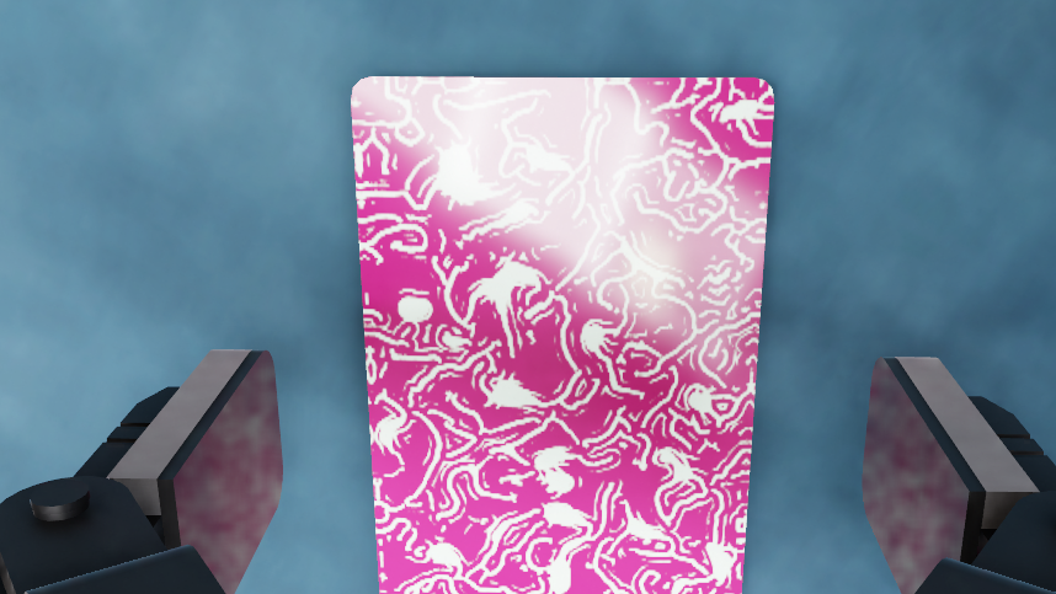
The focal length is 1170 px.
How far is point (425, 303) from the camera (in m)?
0.17
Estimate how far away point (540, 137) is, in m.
0.16
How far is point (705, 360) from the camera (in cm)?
16.8
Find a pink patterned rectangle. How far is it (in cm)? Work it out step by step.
Pixel: (496, 389)
Opposite edges: (365, 353), (756, 355)
Size in the image = sqrt((756 - 365)**2 + (355 - 353)**2) = 391 px
Real size ~ 5.6 cm
Depth = focal length * real size / size in the image = 1170 * 5.6 / 391 = 16.8 cm
